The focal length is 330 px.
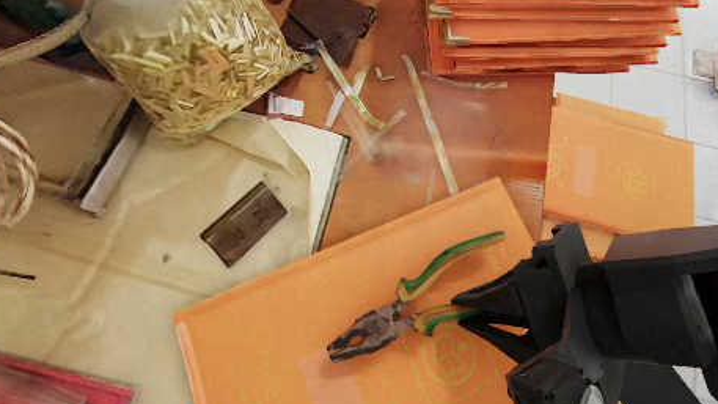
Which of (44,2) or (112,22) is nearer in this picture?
(112,22)

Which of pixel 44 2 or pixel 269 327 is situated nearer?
pixel 269 327

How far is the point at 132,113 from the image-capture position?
35.3cm

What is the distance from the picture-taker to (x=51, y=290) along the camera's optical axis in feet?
1.115

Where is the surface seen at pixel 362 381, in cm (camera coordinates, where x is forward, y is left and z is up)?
(29.8, -0.6, -15.4)

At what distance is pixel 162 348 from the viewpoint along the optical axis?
0.326 m

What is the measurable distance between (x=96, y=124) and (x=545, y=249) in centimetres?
43.6

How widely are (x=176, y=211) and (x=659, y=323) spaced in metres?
0.388

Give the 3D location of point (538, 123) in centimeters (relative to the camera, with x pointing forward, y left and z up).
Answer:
(36.4, -21.2, 9.3)

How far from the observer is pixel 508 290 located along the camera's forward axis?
0.679 feet

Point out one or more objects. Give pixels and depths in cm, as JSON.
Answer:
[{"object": "small dark tag", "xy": [247, 228], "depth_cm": 34.1}, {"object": "green handled pliers", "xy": [374, 326], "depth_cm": 26.9}]

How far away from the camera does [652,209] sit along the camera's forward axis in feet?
2.004

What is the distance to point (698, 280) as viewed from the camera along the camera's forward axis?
154 mm

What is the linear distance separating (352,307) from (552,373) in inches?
7.58

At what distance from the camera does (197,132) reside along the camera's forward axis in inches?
14.55

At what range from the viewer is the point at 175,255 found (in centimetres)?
34.3

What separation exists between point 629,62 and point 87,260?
61.7 centimetres

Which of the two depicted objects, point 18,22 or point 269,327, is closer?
point 269,327
